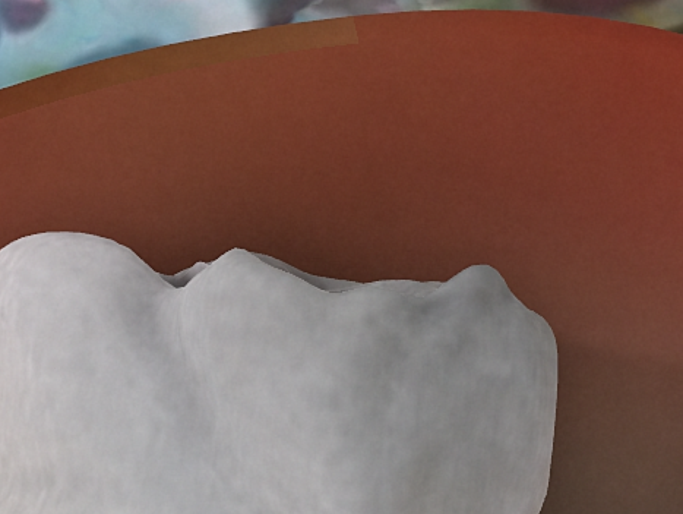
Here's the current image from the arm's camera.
Is it the case that the surface at 636,255 is closer to the camera than the surface at 445,409? Answer in JSON. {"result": false}
Looking at this photo, is the surface at 149,169 farther from the camera than the surface at 19,35? Answer in JSON. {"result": false}
Let me know the depth of the surface at 34,188. Use millimeters. Answer in JSON. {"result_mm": 145}
Need depth of the surface at 661,84 from the camera. Use millimeters. Answer in JSON. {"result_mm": 153}
At what distance from the camera does the surface at 98,106 appear, in millimeters? Answer in JSON. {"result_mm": 148}
